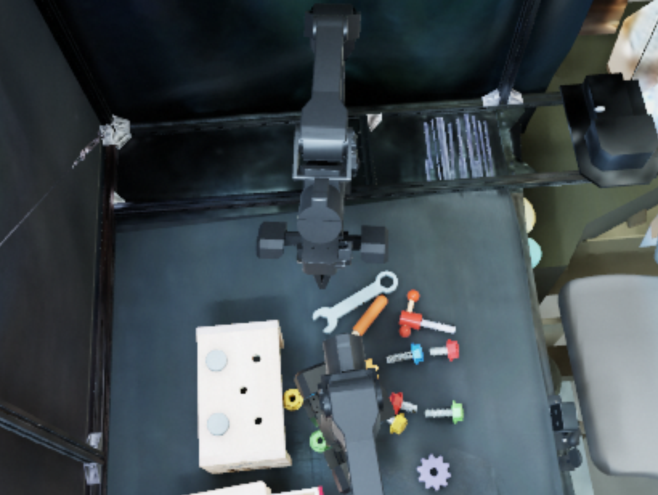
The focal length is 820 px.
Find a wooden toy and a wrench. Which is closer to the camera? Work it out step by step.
Wooden toy: pixel (264, 445), depth: about 119.9 cm
Wrench: pixel (361, 296), depth: about 141.9 cm
Comparison: 119.9 < 141.9
Closer: wooden toy
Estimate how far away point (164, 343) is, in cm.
139.6
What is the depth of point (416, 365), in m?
1.376
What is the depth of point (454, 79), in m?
1.597
